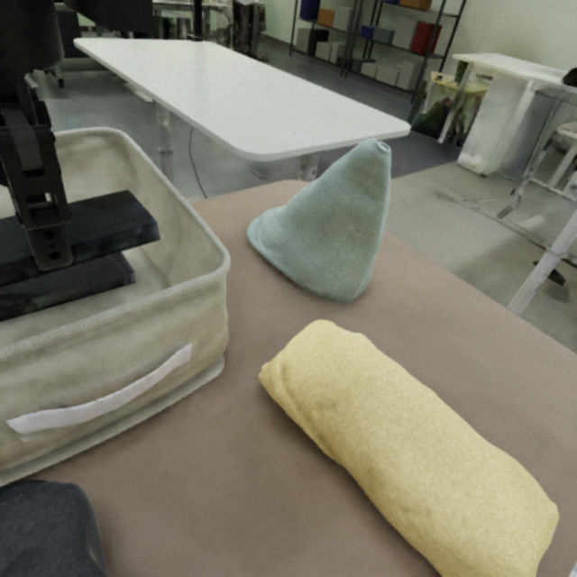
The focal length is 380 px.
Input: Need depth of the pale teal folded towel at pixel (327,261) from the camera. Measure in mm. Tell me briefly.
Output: Estimated at 434 mm.
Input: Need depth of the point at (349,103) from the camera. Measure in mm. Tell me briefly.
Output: Estimated at 1196 mm.
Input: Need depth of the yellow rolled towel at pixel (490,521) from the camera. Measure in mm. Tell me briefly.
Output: Estimated at 231 mm.
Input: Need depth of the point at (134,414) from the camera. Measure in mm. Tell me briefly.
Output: Estimated at 326 mm.
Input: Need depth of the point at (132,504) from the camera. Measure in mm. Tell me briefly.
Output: Estimated at 277 mm.
